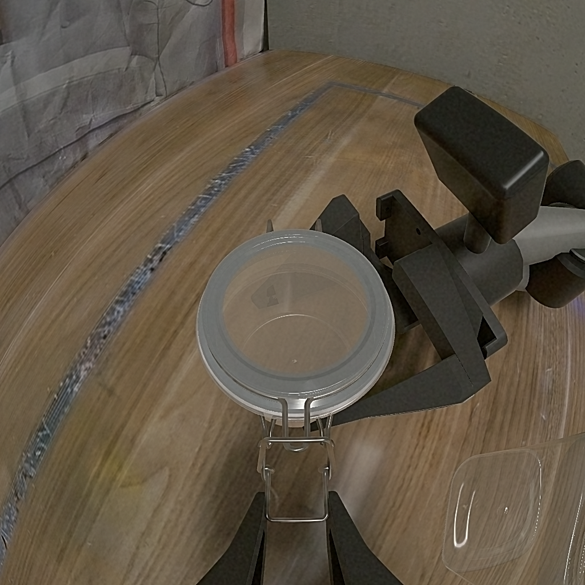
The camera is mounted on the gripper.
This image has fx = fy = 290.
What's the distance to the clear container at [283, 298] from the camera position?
10.6 cm
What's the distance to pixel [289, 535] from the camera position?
12.8 cm
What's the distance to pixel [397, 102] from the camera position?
38.8 cm
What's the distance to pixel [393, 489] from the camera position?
14.0 cm
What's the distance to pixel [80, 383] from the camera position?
17.3 cm
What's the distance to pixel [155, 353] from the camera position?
18.6 cm
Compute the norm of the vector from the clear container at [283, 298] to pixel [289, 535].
13.8 cm
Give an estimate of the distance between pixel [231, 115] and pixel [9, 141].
31.5 cm
